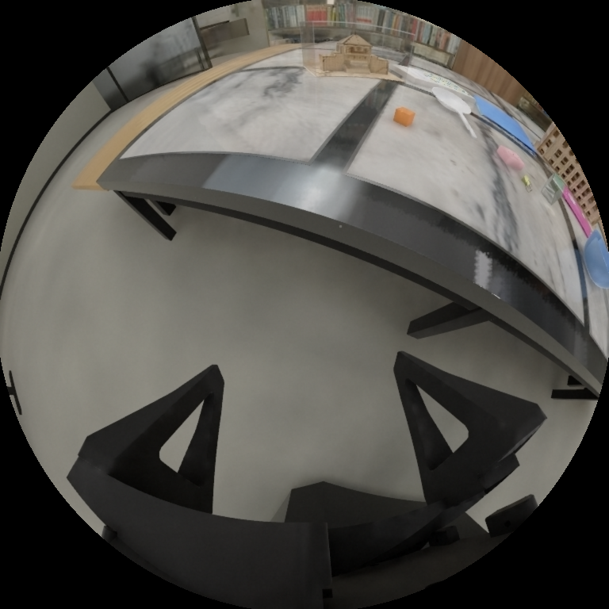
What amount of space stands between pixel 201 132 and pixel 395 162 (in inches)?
13.72

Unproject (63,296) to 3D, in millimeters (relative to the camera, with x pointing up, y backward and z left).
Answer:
(43, -653, 1387)

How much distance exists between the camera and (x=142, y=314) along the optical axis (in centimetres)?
58.6

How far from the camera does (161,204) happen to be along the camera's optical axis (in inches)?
24.16

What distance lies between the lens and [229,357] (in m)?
0.54

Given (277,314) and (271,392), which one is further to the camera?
(277,314)

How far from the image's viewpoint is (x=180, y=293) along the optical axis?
595 millimetres

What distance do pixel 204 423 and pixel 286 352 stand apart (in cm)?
45.6

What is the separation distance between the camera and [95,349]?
565mm

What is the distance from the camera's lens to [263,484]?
0.44m

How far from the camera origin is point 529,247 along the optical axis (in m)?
0.18

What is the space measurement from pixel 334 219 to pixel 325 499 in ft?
1.74

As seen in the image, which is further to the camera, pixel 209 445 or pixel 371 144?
pixel 371 144

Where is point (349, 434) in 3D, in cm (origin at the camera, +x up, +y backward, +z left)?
(-33.7, -47.1, -11.6)

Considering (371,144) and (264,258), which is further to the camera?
(264,258)

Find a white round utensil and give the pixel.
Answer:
(467, 126)

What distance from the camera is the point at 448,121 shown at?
265mm

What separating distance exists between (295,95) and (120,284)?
0.87 metres
